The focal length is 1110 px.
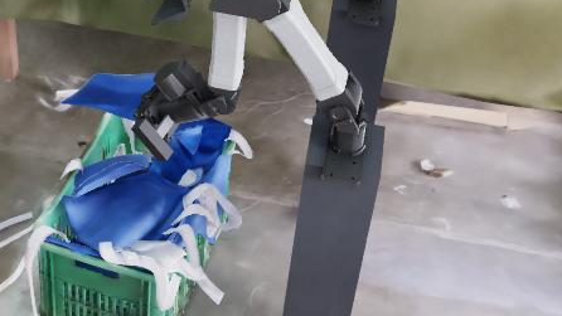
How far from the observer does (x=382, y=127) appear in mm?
2164

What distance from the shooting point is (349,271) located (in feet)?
7.396

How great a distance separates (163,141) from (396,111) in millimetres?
1255

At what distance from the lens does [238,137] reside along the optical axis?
2.719m

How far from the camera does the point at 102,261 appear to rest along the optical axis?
2.400 meters

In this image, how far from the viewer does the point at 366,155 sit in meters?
2.103

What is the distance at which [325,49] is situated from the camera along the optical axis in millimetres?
1980

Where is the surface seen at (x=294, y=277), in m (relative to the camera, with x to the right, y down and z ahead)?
(0.026, 0.244, 2.290)

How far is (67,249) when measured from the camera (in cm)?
241.2

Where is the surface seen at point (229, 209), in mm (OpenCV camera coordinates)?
(-119, 120, 2597)

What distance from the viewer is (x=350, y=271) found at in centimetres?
225.4

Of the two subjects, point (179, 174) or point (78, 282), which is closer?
point (78, 282)

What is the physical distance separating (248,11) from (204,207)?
0.733 m

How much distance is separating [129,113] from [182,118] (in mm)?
186

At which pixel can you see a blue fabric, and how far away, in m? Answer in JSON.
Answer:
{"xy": [222, 164], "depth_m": 2.640}

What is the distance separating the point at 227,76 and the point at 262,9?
0.183 m
